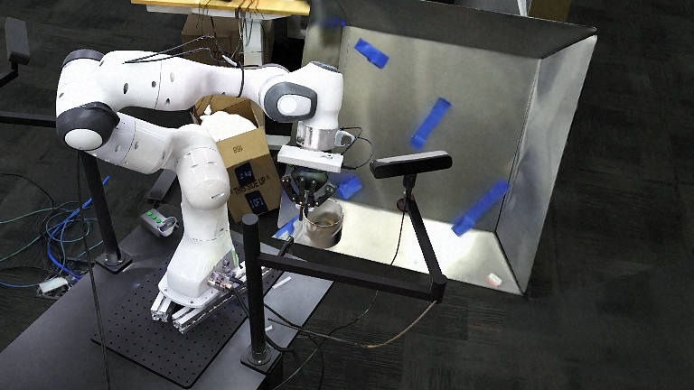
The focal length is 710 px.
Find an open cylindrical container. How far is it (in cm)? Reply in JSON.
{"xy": [320, 219], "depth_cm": 169.1}
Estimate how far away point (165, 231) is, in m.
1.999
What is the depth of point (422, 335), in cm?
275.7
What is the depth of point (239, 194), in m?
3.043
